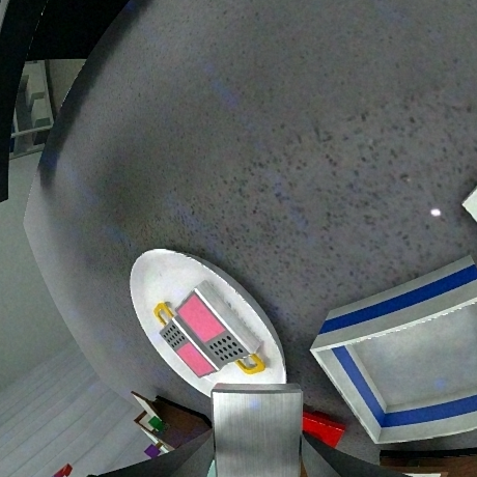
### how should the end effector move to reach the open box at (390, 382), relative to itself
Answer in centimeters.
In the tool frame, the open box at (390, 382) is offset from the fingertips by 9.5 centimeters right, 1.2 centimeters up and 3.2 centimeters forward.

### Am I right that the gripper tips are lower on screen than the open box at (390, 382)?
Yes.

